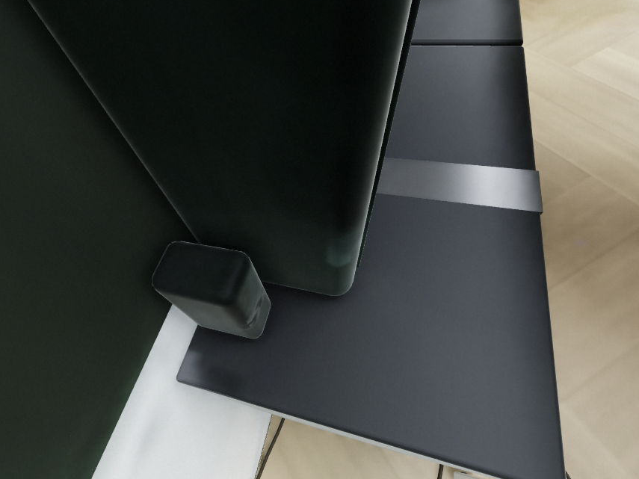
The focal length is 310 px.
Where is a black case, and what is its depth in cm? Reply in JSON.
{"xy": [211, 297], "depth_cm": 17.1}
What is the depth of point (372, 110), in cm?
9.8
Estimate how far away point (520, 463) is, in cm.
18.3
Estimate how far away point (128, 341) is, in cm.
18.2
